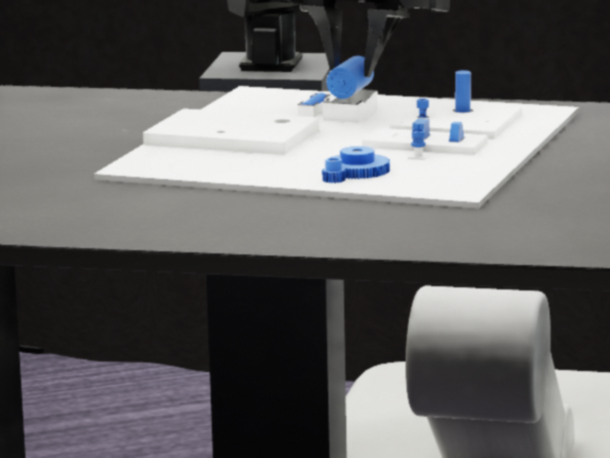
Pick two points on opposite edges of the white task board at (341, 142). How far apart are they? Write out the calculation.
True size ≈ 38.7 cm
Edge pixels: (149, 128), (531, 157)
Size in pixels = √((531 - 149)² + (157 - 128)²) = 383 px
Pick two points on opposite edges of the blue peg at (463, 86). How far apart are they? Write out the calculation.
True size ≈ 4.3 cm
Edge pixels: (463, 71), (463, 112)
Size in pixels = 112 - 71 = 41 px
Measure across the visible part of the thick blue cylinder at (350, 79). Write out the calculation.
True size ≈ 3.3 cm
Edge pixels: (339, 64), (358, 91)
Size in pixels = √((358 - 339)² + (91 - 64)²) = 33 px
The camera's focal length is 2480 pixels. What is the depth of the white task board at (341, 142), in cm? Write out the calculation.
Distance from the camera = focal length · true size / size in pixels = 2480 · 38.7 / 383 = 250.6 cm
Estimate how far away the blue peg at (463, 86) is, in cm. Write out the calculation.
Distance from the camera = focal length · true size / size in pixels = 2480 · 4.3 / 41 = 260.1 cm
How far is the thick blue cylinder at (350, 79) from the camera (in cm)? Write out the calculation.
Distance from the camera = focal length · true size / size in pixels = 2480 · 3.3 / 33 = 248.0 cm
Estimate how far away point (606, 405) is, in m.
3.255
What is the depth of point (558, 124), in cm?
254.6
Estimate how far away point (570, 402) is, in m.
3.268
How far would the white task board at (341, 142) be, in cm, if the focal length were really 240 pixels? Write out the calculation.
Distance from the camera = focal length · true size / size in pixels = 240 · 38.7 / 383 = 24.3 cm
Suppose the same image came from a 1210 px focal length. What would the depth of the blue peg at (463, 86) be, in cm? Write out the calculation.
Distance from the camera = focal length · true size / size in pixels = 1210 · 4.3 / 41 = 126.9 cm
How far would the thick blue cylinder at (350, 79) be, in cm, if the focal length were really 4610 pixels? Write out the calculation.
Distance from the camera = focal length · true size / size in pixels = 4610 · 3.3 / 33 = 461.0 cm
